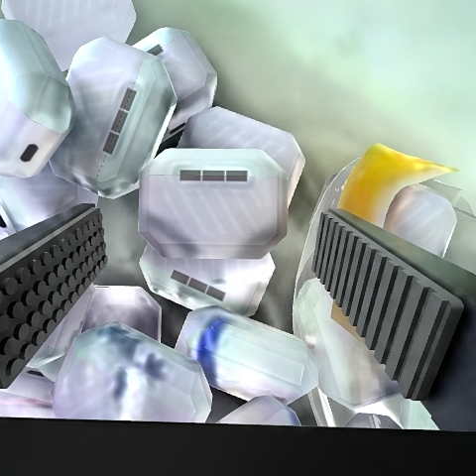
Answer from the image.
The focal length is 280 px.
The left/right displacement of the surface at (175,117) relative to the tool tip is 17 mm left.
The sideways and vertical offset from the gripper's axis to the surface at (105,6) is 49 mm left and 89 mm up.
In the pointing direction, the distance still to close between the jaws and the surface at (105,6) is 55 mm.
